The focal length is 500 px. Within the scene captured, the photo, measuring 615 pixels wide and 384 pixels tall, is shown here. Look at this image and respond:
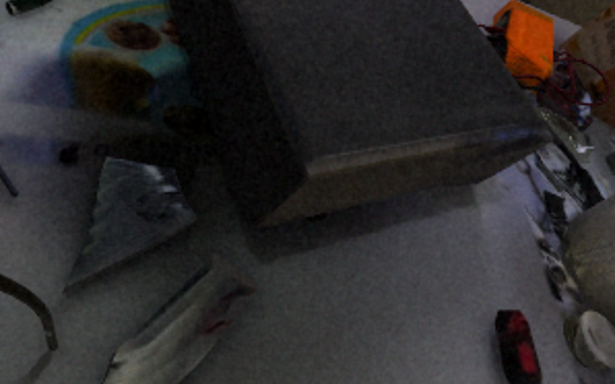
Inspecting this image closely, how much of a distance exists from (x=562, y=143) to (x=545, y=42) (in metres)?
0.143

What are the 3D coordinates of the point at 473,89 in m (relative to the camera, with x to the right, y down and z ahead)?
(0.132, -0.086, 0.414)

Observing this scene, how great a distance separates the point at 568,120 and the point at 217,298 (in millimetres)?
506

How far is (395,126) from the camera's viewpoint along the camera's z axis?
0.348 m

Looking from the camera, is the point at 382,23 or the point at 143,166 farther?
the point at 382,23

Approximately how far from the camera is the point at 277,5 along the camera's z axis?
34.6cm

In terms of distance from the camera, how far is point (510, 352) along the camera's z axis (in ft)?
1.378

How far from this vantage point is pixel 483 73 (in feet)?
1.422

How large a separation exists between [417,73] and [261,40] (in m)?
0.134

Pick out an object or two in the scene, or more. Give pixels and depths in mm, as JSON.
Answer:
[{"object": "large dark grey box", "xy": [265, 23], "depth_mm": 331}]

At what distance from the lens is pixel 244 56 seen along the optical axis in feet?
1.060

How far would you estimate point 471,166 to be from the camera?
0.428m

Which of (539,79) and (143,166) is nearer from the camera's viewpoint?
(143,166)

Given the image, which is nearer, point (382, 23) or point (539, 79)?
point (382, 23)

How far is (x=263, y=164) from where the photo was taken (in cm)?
32.8

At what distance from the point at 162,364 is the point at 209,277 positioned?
5.6cm

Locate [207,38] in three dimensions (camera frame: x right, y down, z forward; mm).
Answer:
(-78, -119, 362)

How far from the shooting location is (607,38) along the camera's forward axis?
675 millimetres
